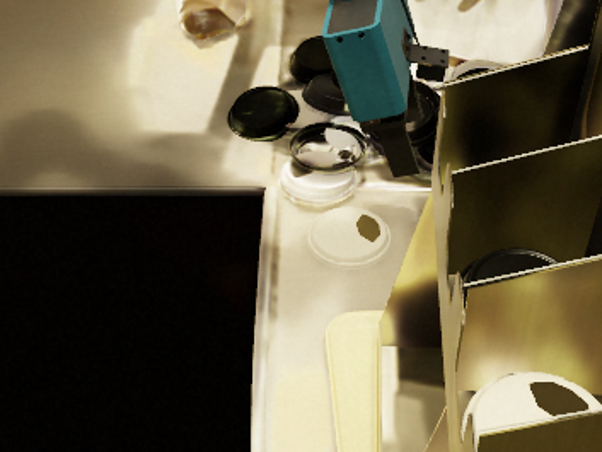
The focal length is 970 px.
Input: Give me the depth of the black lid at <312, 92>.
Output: 46.5 inches.
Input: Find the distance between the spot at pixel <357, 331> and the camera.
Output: That's 36.3 inches.
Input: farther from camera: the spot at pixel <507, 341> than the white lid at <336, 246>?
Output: no
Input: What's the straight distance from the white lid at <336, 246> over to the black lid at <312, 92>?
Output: Around 9.9 inches, point to point.
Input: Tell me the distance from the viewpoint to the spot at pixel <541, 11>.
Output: Roughly 48.4 inches from the viewpoint.
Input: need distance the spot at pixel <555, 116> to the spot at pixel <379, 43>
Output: Around 5.7 inches, point to point.
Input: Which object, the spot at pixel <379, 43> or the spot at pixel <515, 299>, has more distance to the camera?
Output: The spot at pixel <379, 43> is the more distant one.
